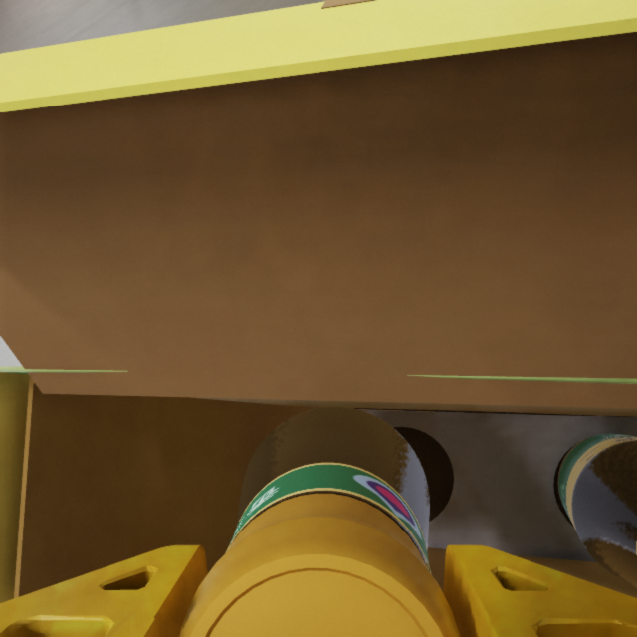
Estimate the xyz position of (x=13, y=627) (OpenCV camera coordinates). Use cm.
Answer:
(-3.2, 3.3, 6.8)

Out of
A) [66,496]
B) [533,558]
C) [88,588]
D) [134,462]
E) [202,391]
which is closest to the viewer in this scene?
[88,588]

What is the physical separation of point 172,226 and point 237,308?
0.88 inches

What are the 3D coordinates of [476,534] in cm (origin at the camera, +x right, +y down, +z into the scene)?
(9.0, 12.4, 36.8)

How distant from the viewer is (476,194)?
0.106m

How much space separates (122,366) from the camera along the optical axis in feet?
0.518

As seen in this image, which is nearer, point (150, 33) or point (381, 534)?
point (381, 534)

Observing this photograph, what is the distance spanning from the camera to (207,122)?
107 mm

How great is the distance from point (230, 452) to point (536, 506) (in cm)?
17.9

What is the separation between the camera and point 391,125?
0.330ft

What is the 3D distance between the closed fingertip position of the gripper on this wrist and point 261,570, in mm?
26

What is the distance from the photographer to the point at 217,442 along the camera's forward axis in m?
0.290

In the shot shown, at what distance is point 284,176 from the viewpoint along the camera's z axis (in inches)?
4.37

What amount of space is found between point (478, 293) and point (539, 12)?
5.7 cm

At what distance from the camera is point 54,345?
0.518 feet

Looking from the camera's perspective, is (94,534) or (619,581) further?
(619,581)

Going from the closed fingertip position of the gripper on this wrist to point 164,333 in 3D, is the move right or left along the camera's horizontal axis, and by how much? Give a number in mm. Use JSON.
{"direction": "left", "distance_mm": 35}

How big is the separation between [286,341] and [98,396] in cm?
9.5

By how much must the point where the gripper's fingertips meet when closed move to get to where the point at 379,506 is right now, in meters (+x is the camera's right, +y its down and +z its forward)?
(0.009, -0.006, 0.012)

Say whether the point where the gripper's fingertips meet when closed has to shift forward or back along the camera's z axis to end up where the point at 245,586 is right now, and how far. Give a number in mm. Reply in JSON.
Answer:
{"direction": "back", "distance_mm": 23}

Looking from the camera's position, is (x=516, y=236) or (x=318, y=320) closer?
(x=516, y=236)

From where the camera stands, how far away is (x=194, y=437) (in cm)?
27.0

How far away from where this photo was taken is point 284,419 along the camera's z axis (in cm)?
36.6

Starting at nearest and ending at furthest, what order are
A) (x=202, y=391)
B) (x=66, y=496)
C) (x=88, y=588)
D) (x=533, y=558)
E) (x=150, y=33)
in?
(x=88, y=588)
(x=150, y=33)
(x=202, y=391)
(x=66, y=496)
(x=533, y=558)

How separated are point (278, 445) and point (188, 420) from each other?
0.334 feet

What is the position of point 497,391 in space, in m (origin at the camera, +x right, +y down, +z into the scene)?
(0.038, 0.016, 0.137)

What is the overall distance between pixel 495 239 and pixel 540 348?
0.028 meters
